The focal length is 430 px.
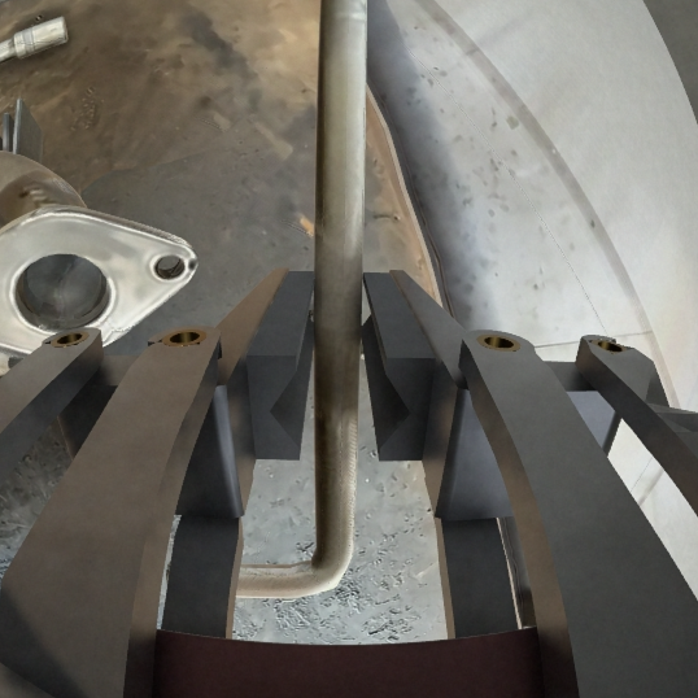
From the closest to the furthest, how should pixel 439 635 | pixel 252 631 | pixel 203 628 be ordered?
pixel 203 628
pixel 252 631
pixel 439 635

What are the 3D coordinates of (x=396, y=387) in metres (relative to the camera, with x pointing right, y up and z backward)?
(0.007, -0.006, -0.065)

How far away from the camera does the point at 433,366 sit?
0.064 m

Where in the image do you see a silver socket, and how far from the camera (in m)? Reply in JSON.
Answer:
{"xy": [39, 34], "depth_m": 0.192}

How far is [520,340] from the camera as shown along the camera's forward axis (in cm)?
5.5

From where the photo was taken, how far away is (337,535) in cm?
12.9

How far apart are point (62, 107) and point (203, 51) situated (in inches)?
4.47

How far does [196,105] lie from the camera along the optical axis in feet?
0.858

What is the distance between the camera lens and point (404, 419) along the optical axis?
6.8cm

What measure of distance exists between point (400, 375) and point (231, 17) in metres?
0.356

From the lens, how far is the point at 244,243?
11.02 inches

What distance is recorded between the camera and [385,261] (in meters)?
0.319

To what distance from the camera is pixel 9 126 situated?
113 mm

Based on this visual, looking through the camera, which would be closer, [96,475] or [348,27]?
[96,475]

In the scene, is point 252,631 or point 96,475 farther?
point 252,631

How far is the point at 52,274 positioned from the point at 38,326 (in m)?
0.018

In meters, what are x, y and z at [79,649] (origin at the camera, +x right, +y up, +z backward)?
(-0.013, -0.014, -0.014)

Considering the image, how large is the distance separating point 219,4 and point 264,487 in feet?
1.274
